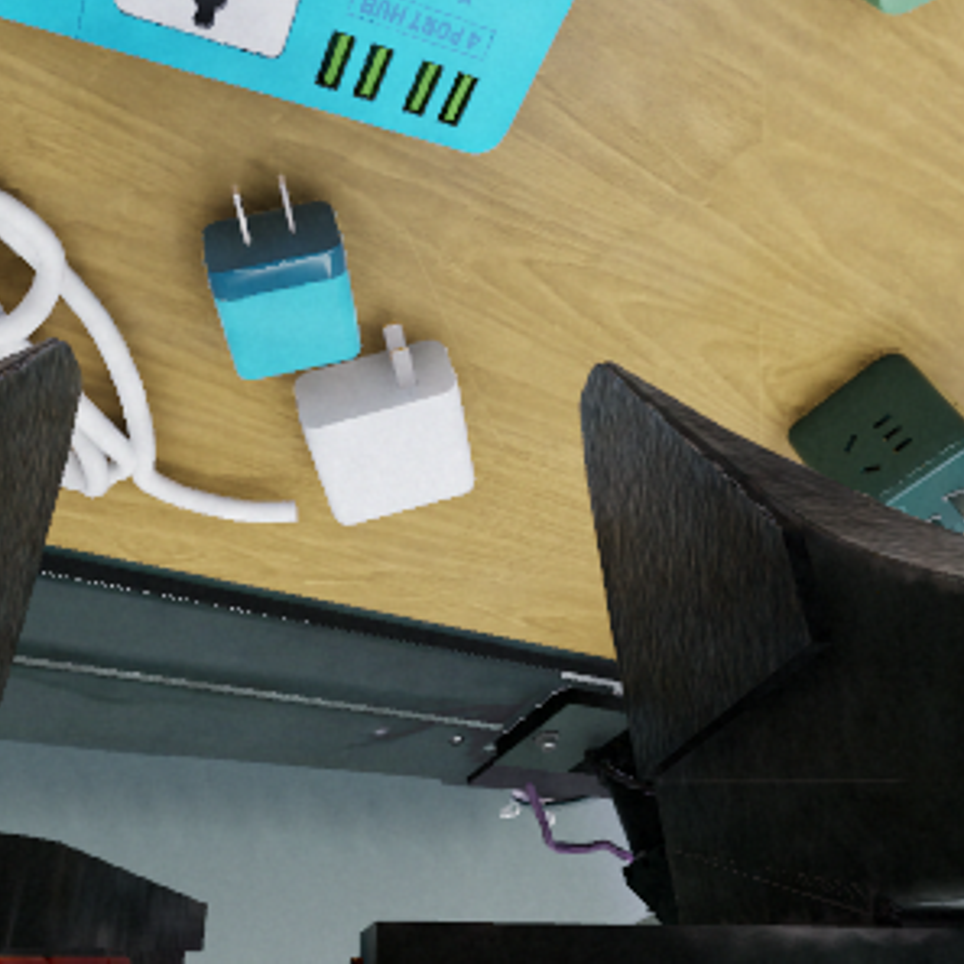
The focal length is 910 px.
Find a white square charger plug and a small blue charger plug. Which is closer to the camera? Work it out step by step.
White square charger plug: at (358, 443), depth ≈ 29.9 cm
Small blue charger plug: at (274, 267), depth ≈ 24.5 cm
Compare the depths: 24.5 < 29.9
Closer to the camera: small blue charger plug
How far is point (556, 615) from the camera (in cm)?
45.5
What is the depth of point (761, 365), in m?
0.356
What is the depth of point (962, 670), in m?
0.063
